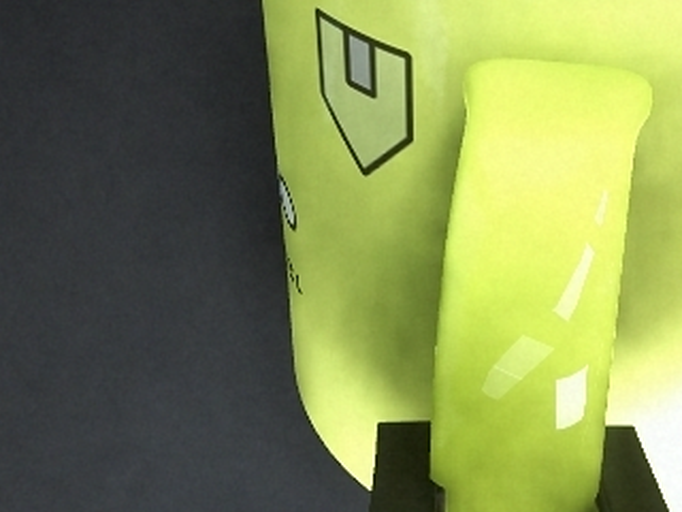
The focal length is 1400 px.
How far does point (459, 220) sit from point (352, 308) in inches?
2.10

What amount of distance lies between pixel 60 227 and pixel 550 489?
0.494 ft

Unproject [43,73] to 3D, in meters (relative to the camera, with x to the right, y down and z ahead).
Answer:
(-0.057, -0.035, 0.273)

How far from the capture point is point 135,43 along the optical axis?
0.27 m

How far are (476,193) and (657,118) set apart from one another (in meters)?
0.03

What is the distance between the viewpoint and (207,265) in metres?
0.26

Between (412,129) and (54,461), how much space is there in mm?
124

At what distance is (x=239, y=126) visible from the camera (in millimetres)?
269

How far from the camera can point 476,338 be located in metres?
0.13

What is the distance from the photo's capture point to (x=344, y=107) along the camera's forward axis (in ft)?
0.54

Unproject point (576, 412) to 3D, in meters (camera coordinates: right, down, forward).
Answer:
(0.023, 0.015, 0.133)

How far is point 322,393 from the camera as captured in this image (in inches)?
8.18

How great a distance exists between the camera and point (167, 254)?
263mm

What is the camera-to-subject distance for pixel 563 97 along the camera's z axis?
0.468 feet

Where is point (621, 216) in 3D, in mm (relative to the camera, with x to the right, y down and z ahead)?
(27, -4, 134)

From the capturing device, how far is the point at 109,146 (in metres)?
0.27
